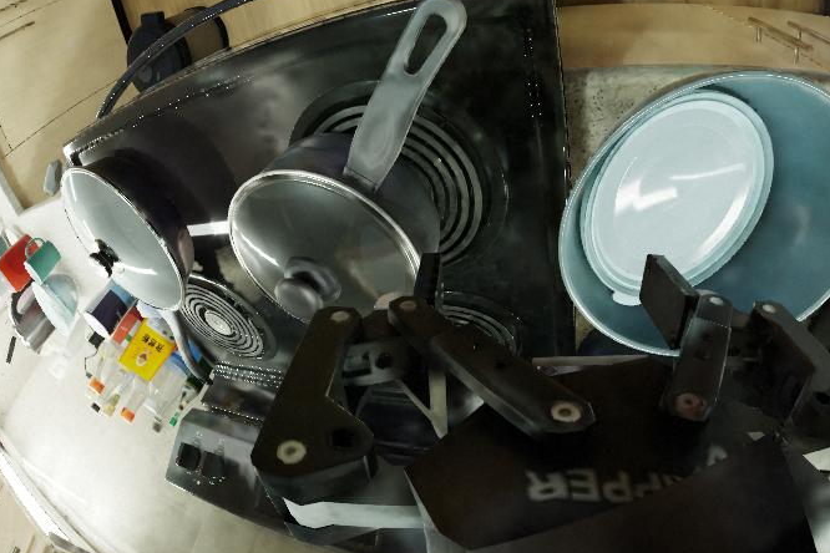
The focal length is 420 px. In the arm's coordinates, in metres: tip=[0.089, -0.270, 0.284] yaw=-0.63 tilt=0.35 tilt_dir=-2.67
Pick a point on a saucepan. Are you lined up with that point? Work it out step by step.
Saucepan: at (368, 150)
Where the gripper would land: (548, 100)
Error right in the image ≈ -0.121 m
Error up in the image ≈ -0.014 m
Image right, in the arm's axes = (cos(yaw), sin(yaw)) = (cos(-0.63), sin(-0.63)) = (0.808, -0.589)
Image up, in the arm's axes = (-sin(yaw), cos(yaw)) = (0.589, 0.808)
Move = error right × image right + error up × image up = -0.121 × (0.808, -0.589) + (-0.014) × (0.589, 0.808) = (-0.106, 0.060) m
Target = tip + move = (0.089, -0.270) + (-0.106, 0.060) = (-0.017, -0.210) m
Distance to move = √((-0.106)² + 0.060²) = 0.122 m
Lined up (within 0.02 m)? 0.122 ≥ 0.02, so no
